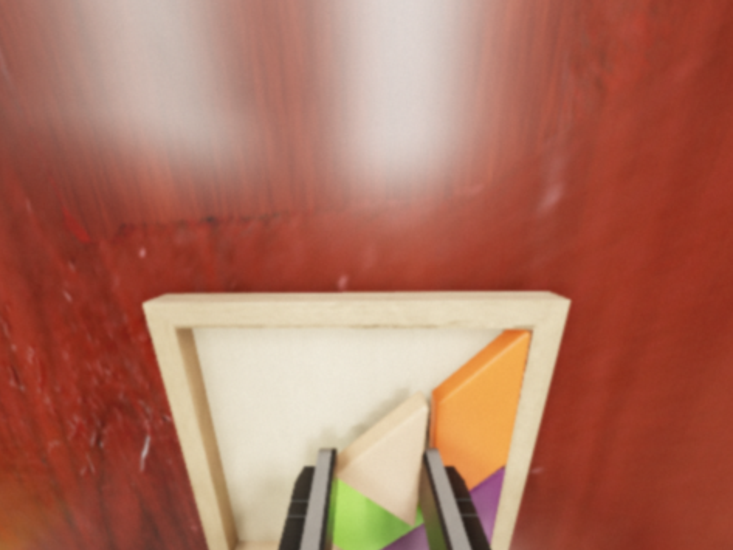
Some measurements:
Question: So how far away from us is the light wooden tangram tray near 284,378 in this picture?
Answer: about 103 millimeters

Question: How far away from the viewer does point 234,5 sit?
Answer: about 77 millimeters

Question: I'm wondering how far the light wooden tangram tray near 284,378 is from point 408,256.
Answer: about 77 millimeters

